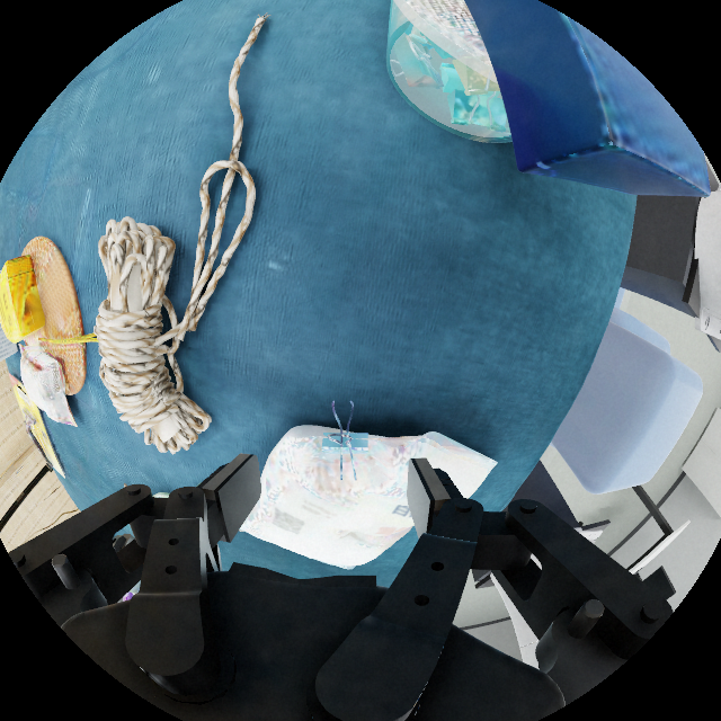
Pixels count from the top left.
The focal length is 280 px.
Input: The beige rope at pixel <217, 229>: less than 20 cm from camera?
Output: Yes.
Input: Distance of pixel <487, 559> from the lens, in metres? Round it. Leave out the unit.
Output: 0.06
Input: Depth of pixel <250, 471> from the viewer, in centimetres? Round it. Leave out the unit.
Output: 10
